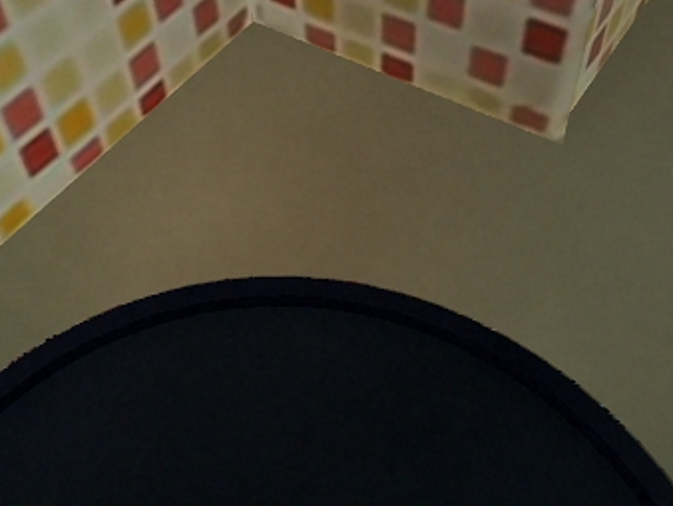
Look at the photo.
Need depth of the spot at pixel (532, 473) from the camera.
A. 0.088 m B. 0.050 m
A. 0.088 m
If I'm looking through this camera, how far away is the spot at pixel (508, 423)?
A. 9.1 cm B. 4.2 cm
A. 9.1 cm
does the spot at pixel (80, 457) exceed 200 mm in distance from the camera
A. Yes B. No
B. No
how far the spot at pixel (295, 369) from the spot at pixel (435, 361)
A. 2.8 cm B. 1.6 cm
B. 1.6 cm
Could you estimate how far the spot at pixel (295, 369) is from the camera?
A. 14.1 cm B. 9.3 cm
B. 9.3 cm
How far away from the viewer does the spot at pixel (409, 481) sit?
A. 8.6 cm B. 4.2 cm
A. 8.6 cm
